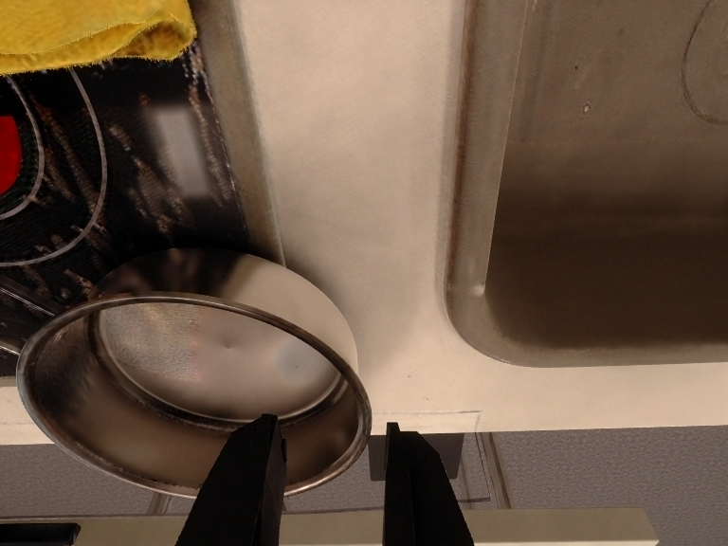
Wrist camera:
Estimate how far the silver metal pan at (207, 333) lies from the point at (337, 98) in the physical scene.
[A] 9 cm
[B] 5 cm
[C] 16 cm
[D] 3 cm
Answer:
A
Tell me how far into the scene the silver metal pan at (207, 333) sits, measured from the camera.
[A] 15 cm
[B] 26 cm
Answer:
A
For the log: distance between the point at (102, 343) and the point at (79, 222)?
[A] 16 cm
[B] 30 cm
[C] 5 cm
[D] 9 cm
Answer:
C
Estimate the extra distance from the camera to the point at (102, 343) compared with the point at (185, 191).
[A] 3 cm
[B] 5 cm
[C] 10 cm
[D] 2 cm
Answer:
A
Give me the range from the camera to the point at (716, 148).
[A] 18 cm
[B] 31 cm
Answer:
A
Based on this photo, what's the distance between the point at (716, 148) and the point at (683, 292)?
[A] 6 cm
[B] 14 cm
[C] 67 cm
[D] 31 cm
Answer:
A
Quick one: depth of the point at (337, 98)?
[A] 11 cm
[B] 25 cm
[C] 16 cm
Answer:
A
